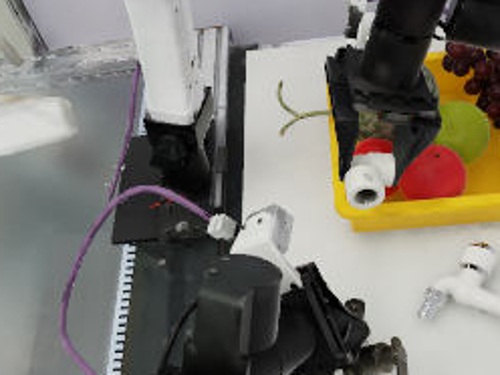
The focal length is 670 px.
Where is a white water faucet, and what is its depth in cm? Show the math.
Pixel: (476, 253)
Opposite edges: (475, 306), (477, 241)
Apparent size = sqrt((477 - 475)**2 + (306 - 241)**2) = 65 px
True size ~ 7.2 cm
Distance from the camera = focal length * true size / apparent size = 670 * 7.2 / 65 = 74.2 cm
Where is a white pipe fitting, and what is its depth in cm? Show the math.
Pixel: (359, 186)
Opposite edges: (369, 153), (369, 207)
Apparent size = 207 - 153 = 54 px
True size ~ 5.5 cm
Distance from the camera = focal length * true size / apparent size = 670 * 5.5 / 54 = 68.2 cm
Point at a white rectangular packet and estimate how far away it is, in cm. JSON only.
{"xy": [11, 113], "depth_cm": 101.4}
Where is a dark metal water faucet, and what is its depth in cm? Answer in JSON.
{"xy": [367, 365], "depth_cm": 62.3}
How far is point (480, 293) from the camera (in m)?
0.716
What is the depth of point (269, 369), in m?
0.527
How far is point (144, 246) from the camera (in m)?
0.853
